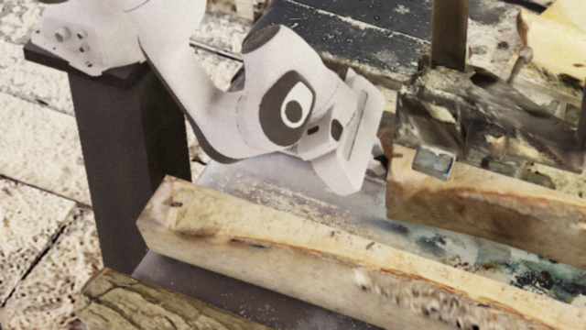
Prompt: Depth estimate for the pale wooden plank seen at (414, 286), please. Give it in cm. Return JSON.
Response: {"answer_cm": 206}

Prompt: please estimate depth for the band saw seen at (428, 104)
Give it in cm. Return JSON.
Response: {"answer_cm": 211}

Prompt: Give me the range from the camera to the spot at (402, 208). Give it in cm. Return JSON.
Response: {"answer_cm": 224}

